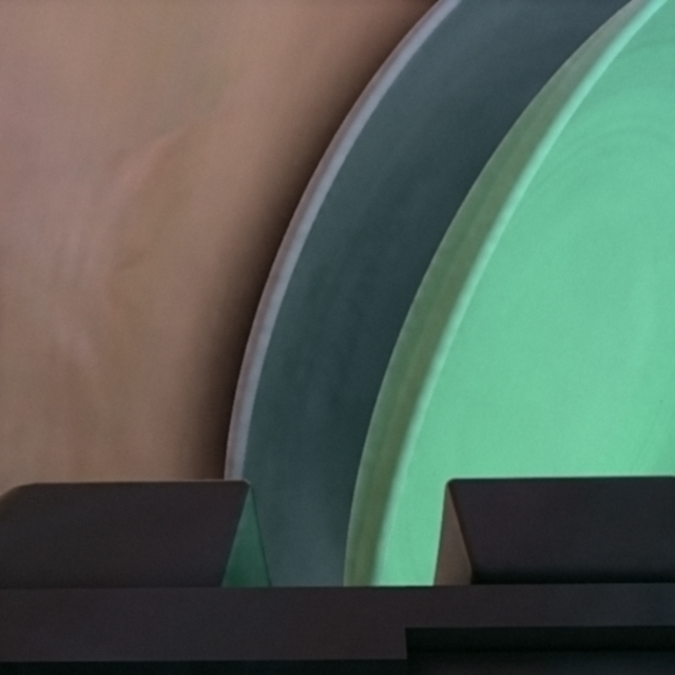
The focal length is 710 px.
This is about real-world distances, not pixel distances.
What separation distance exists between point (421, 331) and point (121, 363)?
0.060 m

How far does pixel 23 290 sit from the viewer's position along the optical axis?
12.2cm

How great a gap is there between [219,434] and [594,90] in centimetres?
12.1

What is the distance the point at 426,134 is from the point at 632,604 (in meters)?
0.148

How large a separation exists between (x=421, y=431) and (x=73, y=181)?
100 mm

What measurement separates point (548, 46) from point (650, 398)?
15.3 centimetres

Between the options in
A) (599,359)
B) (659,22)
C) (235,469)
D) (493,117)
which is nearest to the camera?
(235,469)

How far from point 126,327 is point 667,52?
6.06 inches

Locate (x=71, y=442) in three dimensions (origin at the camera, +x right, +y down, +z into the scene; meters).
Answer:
(-0.052, 0.020, 0.138)

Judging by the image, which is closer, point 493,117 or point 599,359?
point 493,117

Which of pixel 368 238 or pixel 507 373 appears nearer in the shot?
pixel 368 238

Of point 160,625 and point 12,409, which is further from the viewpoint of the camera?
point 12,409

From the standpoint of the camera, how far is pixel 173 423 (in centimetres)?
15.3

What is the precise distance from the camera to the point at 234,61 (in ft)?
0.445

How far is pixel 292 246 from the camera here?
13.5 centimetres

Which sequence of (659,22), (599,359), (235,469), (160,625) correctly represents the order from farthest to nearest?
(599,359), (659,22), (235,469), (160,625)

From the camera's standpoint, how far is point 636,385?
27.6 cm

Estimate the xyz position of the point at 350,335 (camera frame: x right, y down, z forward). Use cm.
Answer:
(0.3, 0.0, 17.8)

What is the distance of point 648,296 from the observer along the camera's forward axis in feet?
0.841

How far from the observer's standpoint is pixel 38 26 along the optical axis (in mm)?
110

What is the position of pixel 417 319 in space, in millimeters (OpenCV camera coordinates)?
(14, -3, 126)

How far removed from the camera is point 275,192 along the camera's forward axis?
152mm

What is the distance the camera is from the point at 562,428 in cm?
24.2
